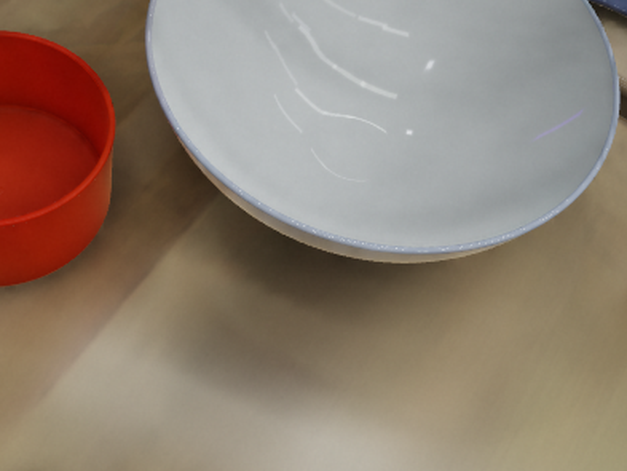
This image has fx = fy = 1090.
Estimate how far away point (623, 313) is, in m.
0.440
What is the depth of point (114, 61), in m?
0.475
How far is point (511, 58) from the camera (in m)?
0.451
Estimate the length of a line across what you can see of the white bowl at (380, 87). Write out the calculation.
Real size ≈ 17.5 cm
Edge pixels: (145, 28), (615, 132)
Size in the image = √((615 − 145)² + (132 − 28)²) = 481 px
